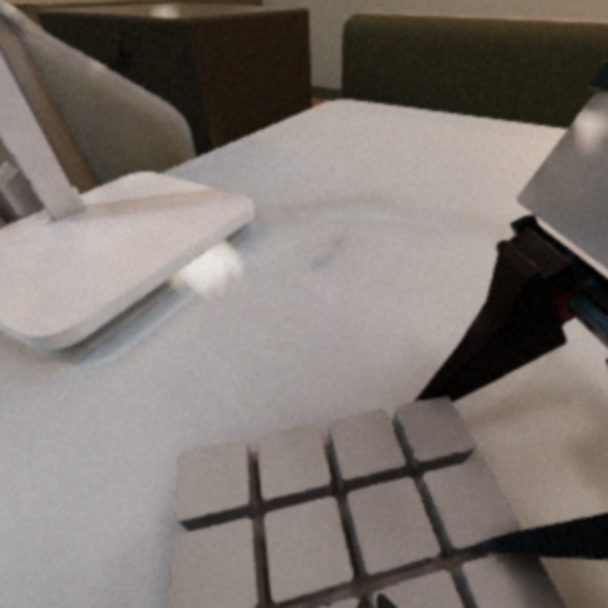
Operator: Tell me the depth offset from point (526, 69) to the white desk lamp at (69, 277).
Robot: Around -87.6 cm, I think.
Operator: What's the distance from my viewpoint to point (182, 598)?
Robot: The depth is 10.3 cm.
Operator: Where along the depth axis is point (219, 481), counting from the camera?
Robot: Around 13.1 cm.
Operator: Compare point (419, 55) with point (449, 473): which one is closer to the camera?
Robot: Closer: point (449, 473)
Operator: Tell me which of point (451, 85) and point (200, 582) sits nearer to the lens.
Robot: Point (200, 582) is nearer.
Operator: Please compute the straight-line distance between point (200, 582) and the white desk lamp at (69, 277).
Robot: I get 22.4 cm.
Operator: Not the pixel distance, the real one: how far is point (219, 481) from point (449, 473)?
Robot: They're about 9.2 cm apart.
